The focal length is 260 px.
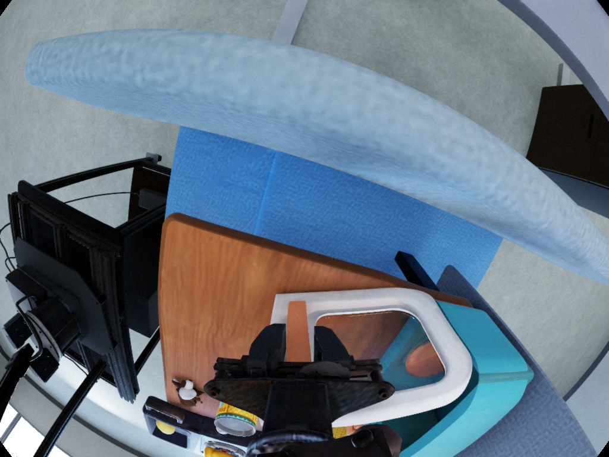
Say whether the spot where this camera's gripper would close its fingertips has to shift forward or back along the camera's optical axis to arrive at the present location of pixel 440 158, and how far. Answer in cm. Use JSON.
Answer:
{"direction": "back", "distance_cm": 7.2}

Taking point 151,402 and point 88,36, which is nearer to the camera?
point 88,36

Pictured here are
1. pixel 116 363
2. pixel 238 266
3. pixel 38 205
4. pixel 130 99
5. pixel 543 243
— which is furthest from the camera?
pixel 116 363

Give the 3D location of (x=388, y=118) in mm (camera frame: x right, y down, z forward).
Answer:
(36, -48, 99)

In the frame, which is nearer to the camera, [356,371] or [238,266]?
[356,371]

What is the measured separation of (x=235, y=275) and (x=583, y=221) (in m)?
0.33

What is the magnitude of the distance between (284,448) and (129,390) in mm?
627

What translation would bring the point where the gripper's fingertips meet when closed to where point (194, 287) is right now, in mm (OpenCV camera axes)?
(-127, -14, 101)

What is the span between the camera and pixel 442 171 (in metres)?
0.11

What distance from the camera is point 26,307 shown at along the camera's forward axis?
24.3 cm

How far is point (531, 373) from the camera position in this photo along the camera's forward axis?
14.8 cm

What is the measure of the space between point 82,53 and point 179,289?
266 mm

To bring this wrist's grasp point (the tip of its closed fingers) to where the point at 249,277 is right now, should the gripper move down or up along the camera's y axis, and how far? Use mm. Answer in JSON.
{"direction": "up", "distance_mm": 30}

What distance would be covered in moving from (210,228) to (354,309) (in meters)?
0.17

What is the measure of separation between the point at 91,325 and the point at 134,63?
44.7cm

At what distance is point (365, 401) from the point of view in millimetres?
114

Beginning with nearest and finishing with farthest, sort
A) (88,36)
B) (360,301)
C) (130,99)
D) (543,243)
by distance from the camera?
(88,36) < (130,99) < (543,243) < (360,301)

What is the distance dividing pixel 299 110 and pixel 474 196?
10.5cm

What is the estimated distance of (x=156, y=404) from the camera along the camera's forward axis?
0.35 metres

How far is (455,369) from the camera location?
0.15 meters

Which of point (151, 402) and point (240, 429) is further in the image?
point (151, 402)

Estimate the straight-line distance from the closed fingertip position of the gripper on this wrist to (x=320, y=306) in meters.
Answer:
0.07

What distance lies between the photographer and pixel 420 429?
0.23 m

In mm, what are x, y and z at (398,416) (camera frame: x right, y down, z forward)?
(62, 125, 130)

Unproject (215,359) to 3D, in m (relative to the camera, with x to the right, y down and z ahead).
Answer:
(-0.129, 0.189, 0.322)

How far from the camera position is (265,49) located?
0.09 m

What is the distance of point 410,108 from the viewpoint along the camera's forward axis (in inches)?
3.84
